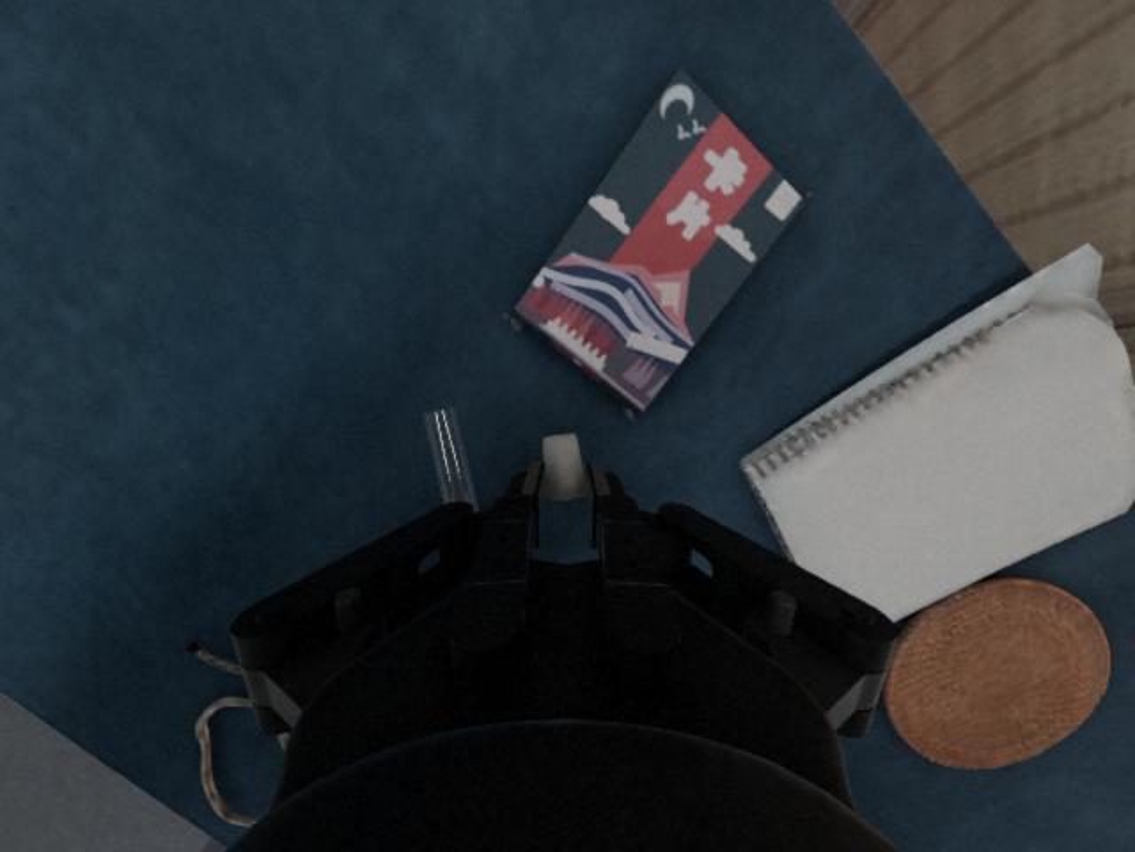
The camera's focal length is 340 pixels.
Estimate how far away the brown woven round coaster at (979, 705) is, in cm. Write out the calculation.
Actual size ≈ 15.6 cm
Edge pixels: (892, 724), (1099, 621)
Size in pixels = √((1099 − 892)² + (724 − 621)²) = 231 px
Depth = focal length × actual size ÷ size in pixels = 340 × 15.6 ÷ 231 = 23.0 cm
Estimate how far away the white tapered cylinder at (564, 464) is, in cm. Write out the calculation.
Actual size ≈ 2.8 cm
Edge pixels: (563, 435), (566, 500)
Size in pixels = √((566 − 563)² + (500 − 435)²) = 65 px
Depth = focal length × actual size ÷ size in pixels = 340 × 2.8 ÷ 65 = 14.6 cm
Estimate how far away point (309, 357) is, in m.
0.211
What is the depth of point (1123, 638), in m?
0.243
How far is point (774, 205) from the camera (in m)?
0.180
